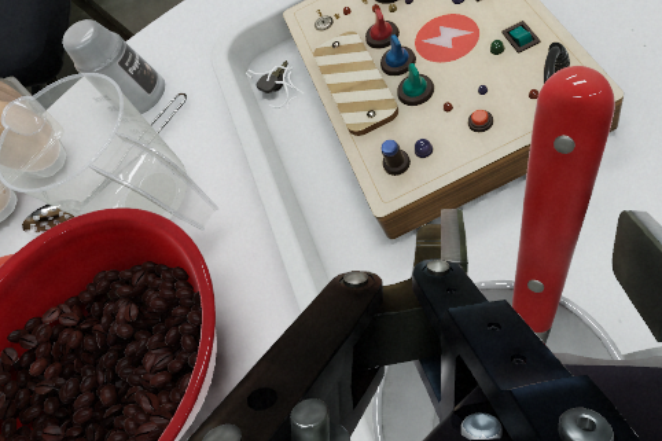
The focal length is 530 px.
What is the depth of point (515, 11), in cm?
33.0
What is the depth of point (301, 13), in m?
0.381
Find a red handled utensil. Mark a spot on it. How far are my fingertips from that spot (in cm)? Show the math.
Where the fingertips would meet: pixel (537, 236), depth ≈ 16.7 cm
Red handled utensil: pixel (574, 166), depth ≈ 13.2 cm
Forward = object depth - fingertip depth = 13.2 - 16.7 = -3.5 cm
Right of the fingertips ≈ 0.0 cm
Down from the fingertips ≈ -1.9 cm
Straight-line distance = √(forward² + right² + down²) = √((-3.5)² + 0.0² + (-1.9)²) = 4.0 cm
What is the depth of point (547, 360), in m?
0.083
